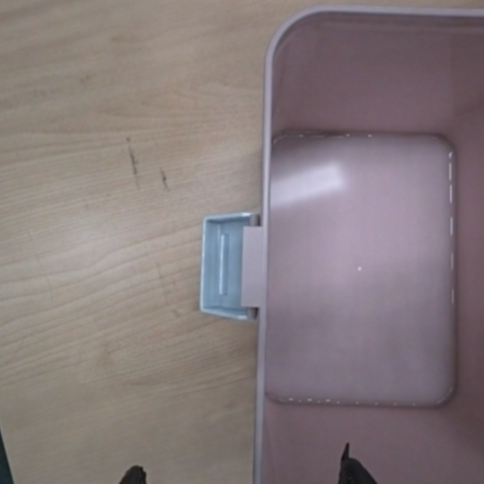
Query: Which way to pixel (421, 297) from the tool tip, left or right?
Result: Right.
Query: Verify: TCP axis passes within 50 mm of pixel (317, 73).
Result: No.
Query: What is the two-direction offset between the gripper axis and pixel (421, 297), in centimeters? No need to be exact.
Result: Right: 13 cm / down: 4 cm.
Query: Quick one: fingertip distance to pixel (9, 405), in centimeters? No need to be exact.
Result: 25 cm.
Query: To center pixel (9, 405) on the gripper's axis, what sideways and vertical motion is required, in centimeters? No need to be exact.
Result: Left: 18 cm / down: 11 cm.
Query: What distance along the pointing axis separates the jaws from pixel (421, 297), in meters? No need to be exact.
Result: 0.16 m.
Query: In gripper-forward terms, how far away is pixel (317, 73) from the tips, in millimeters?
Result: 138 mm.
